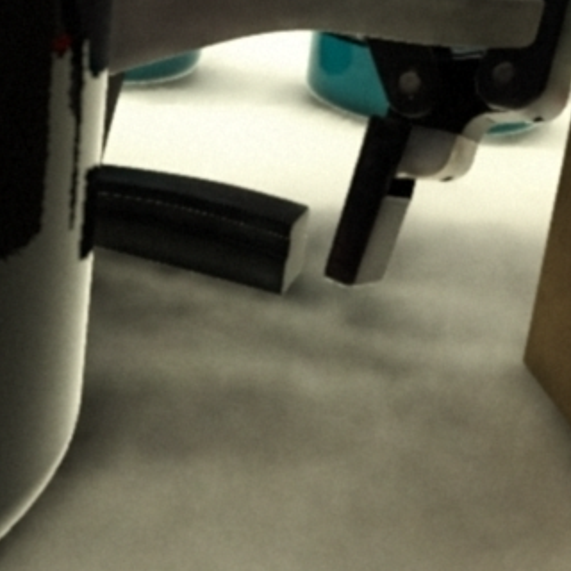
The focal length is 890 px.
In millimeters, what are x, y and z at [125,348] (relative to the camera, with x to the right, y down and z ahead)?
(-31, 12, 176)

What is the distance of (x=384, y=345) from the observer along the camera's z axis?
0.191 metres

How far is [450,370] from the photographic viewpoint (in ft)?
0.606

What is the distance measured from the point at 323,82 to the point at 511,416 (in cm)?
24.5

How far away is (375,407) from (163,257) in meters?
0.070

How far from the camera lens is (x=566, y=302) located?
0.169m

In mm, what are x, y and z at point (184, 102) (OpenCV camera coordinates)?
(-42, -76, 369)

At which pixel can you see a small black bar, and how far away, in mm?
(157, 232), 210 mm

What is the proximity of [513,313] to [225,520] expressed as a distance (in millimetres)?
107

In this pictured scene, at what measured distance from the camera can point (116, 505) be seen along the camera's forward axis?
5.23 inches

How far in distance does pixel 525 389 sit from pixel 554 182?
0.531 feet

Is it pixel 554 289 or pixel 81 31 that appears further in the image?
pixel 554 289

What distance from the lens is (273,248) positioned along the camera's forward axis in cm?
20.4

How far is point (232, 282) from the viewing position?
0.684 feet

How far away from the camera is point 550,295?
0.176 m

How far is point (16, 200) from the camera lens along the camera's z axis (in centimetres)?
9.5
